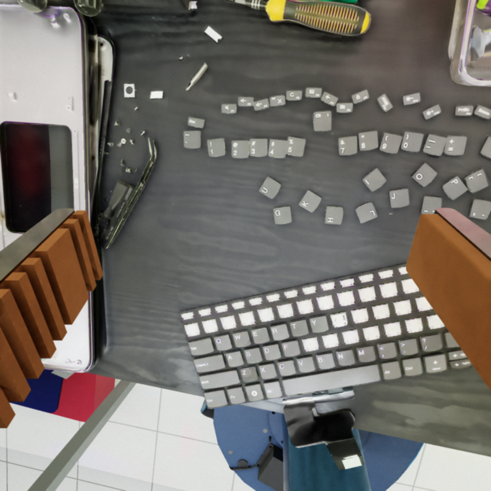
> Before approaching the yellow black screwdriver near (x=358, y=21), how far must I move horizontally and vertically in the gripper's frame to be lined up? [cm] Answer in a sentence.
The in-plane displacement from the gripper axis to the yellow black screwdriver near (x=358, y=21) amounts to 8.2 cm right and 5.2 cm up.
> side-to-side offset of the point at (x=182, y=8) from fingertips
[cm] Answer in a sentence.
Laterally, the point at (x=182, y=8) lies away from the gripper tips by 5.4 cm left.
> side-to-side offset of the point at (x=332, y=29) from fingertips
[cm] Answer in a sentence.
Laterally, the point at (x=332, y=29) lies away from the gripper tips by 6.4 cm right.
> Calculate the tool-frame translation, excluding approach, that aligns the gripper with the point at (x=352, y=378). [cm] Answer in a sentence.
In the gripper's own frame, pointing the fingers straight at the point at (x=352, y=378) calls for a shift of 9.9 cm right and 23.7 cm down.
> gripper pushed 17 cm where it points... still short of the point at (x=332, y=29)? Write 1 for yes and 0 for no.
1
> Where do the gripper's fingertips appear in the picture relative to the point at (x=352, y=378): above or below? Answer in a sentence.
The gripper's fingertips appear above the point at (x=352, y=378) in the picture.
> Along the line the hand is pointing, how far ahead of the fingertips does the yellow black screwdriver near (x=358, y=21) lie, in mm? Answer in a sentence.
Ignoring sideways offset, the yellow black screwdriver near (x=358, y=21) is ahead of the fingertips along the tool axis by 242 mm.
